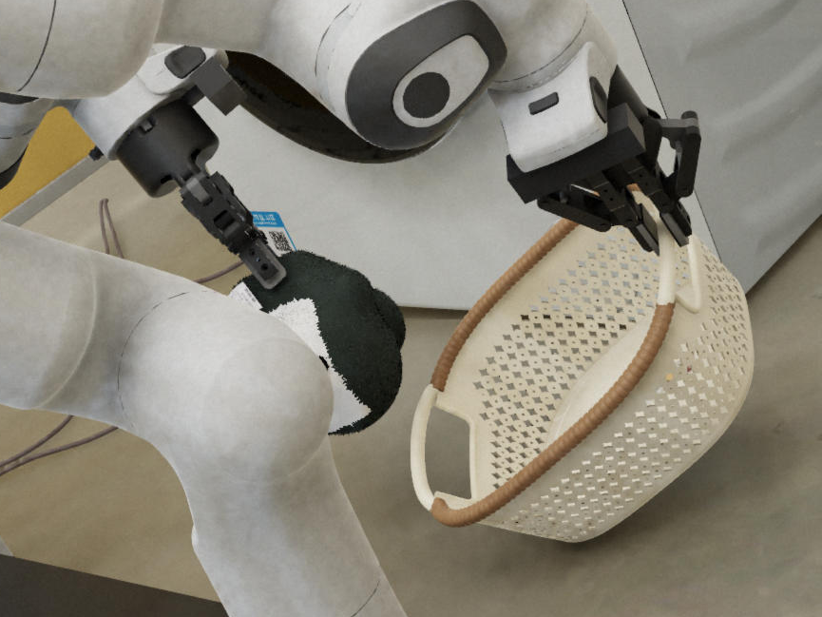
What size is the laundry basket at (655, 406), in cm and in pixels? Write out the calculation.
Real size ≈ 28.9 cm
Opposite edges: (442, 524), (713, 253)
Size in pixels = √((713 - 442)² + (524 - 253)²) = 383 px
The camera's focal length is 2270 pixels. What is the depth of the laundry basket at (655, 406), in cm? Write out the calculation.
Depth = focal length · real size / size in pixels = 2270 · 28.9 / 383 = 171.3 cm
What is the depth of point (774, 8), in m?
1.990
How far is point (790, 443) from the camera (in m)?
1.784
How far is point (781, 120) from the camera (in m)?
2.007
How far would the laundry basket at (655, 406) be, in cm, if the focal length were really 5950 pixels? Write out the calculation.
Depth = focal length · real size / size in pixels = 5950 · 28.9 / 383 = 449.0 cm
